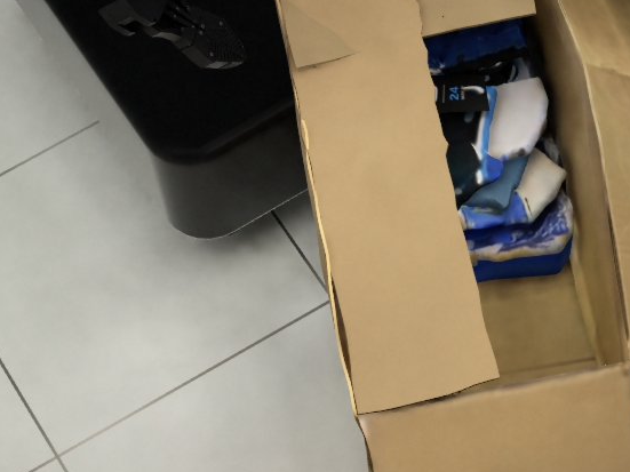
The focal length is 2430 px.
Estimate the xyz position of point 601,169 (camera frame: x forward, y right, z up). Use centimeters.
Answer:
(279.7, 33.2, 7.7)

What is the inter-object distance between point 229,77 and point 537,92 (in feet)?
1.561

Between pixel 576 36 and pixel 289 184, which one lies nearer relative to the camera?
pixel 576 36

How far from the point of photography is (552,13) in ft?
9.752

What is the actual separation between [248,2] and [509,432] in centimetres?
92.2

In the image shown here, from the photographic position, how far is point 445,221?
275.8cm

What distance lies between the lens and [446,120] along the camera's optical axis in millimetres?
3004

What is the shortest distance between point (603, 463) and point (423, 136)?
441 millimetres

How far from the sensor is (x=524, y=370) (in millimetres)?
3015

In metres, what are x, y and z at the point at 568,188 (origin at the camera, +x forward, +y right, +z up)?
(3.034, 0.318, 0.060)

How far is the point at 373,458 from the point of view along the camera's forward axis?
2677mm

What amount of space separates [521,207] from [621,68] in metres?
0.227

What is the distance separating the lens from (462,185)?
2976 millimetres

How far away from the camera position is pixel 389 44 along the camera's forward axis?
113.58 inches

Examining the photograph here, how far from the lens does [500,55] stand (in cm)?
301.8

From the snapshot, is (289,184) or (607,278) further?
(289,184)

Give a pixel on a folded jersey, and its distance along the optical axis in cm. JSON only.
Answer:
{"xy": [524, 200], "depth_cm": 299.9}

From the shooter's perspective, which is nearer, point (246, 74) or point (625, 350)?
point (625, 350)
